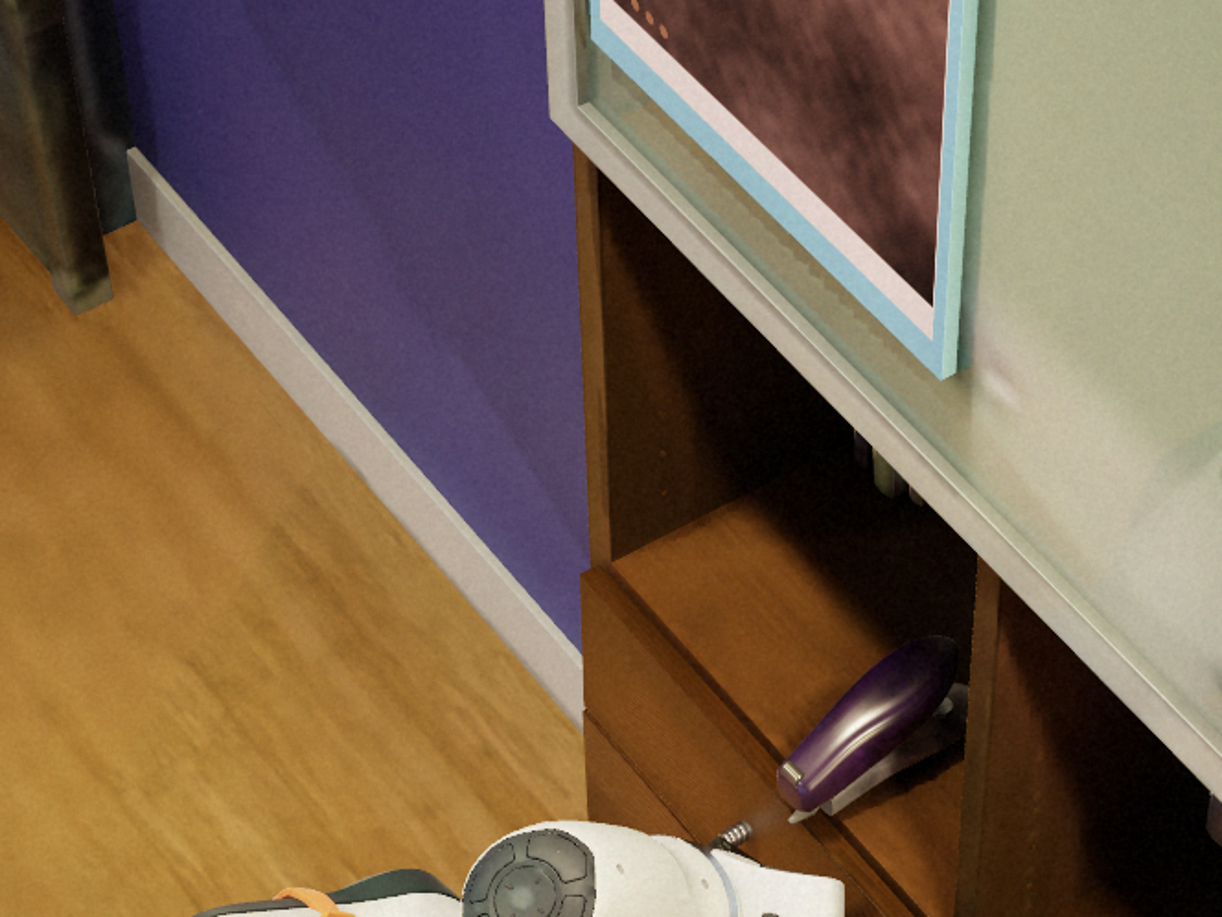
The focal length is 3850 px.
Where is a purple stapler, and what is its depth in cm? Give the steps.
Position in the image: (882, 739)
Edges: (776, 784), (954, 677)
Size in the image = sqrt((954 - 776)^2 + (784 - 677)^2) = 208 px
Actual size: about 11.4 cm
Distance = focal length * actual size / size in the image = 3850 * 11.4 / 208 = 211.0 cm
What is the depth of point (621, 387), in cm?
213.8
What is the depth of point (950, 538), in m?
2.25
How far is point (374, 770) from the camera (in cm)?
353.4
